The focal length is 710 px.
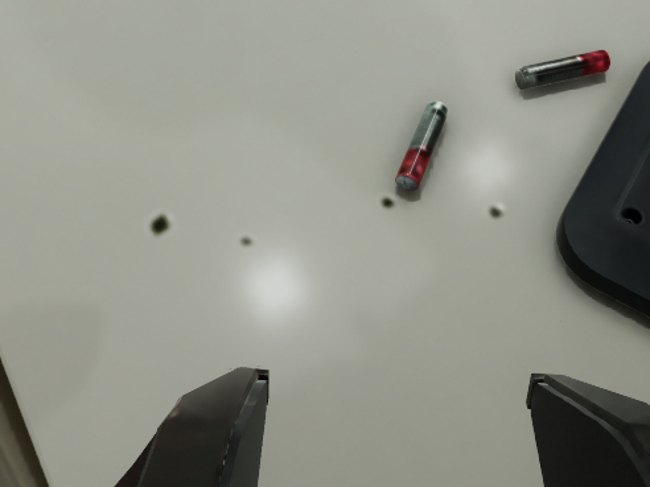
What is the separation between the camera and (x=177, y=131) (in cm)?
30.2

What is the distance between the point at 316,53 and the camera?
32.8 cm

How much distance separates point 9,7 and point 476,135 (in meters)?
0.226

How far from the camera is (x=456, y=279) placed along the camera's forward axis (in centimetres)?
26.9

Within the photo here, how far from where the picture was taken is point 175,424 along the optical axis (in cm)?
7.4

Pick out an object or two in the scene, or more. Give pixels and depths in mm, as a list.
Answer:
- battery (408,166): 283 mm

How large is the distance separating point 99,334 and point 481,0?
23.9 cm

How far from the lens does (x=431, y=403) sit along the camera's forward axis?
244 mm

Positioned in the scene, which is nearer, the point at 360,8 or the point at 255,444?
the point at 255,444

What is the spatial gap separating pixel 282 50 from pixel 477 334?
16.0 cm

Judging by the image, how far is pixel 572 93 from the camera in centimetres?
32.0

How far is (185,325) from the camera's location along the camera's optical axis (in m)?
0.257

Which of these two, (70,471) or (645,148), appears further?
(645,148)

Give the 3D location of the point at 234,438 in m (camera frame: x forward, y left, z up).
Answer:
(0.074, 0.009, -0.020)

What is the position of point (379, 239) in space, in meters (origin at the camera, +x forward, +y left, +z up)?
(0.277, -0.021, 0.002)

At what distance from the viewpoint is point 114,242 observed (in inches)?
10.77

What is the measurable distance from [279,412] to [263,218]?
0.256 feet

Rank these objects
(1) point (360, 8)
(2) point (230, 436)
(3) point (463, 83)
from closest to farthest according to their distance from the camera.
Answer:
(2) point (230, 436) < (3) point (463, 83) < (1) point (360, 8)
